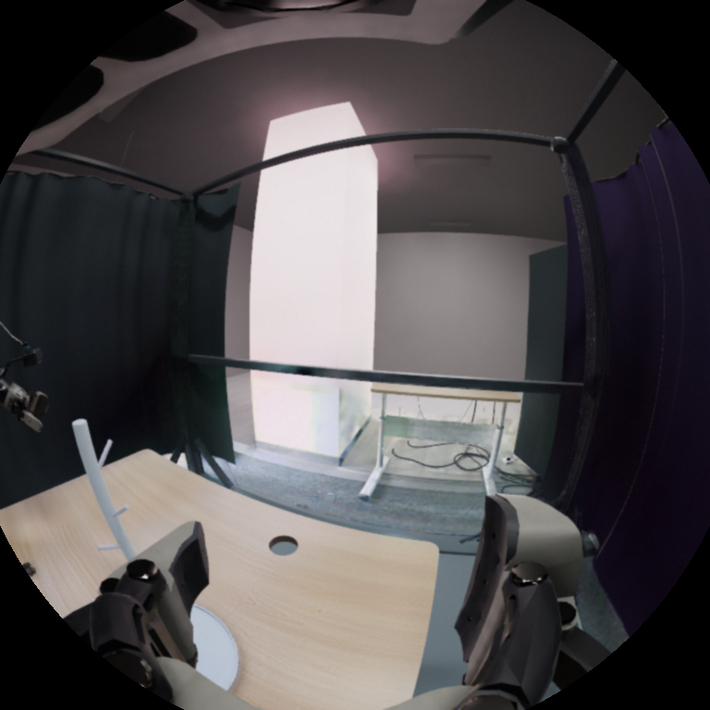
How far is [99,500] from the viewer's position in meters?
0.188

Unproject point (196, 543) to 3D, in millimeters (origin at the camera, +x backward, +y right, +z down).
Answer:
(-61, -50, 60)

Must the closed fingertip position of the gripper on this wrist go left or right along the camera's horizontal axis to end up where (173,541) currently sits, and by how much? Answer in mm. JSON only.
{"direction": "left", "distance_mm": 49}

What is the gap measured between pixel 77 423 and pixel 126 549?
0.186 m

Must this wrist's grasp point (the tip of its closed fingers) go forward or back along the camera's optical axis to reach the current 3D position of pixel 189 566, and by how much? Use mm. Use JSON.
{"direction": "back", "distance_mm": 31}

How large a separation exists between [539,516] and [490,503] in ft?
0.054

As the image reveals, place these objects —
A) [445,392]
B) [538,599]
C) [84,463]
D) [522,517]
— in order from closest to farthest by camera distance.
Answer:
[538,599], [522,517], [84,463], [445,392]

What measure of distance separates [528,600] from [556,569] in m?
0.019

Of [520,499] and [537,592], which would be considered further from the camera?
[520,499]

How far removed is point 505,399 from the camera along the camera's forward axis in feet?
4.020

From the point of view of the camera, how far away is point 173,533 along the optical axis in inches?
2.39

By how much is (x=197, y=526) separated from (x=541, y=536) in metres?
0.102

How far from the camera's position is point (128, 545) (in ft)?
0.681

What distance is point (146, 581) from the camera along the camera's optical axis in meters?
0.031

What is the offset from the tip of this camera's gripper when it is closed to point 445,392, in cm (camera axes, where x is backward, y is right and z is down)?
(-129.2, 48.5, 12.6)

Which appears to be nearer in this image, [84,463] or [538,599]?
[538,599]

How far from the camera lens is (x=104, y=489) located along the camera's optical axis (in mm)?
197

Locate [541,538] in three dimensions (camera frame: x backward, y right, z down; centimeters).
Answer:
(-4.0, 4.1, 4.0)

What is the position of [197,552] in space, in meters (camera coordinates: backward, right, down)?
(-0.060, -0.051, 0.063)

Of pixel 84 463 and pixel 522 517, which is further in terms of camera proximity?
pixel 84 463

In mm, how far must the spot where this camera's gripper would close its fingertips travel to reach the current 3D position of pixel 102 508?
340

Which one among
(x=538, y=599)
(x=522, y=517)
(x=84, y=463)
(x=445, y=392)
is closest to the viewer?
(x=538, y=599)

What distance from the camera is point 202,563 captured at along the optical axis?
0.201 feet

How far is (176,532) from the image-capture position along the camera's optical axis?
0.062 m

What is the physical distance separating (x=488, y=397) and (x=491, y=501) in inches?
53.79

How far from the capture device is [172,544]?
0.055 meters

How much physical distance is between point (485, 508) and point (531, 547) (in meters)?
0.023
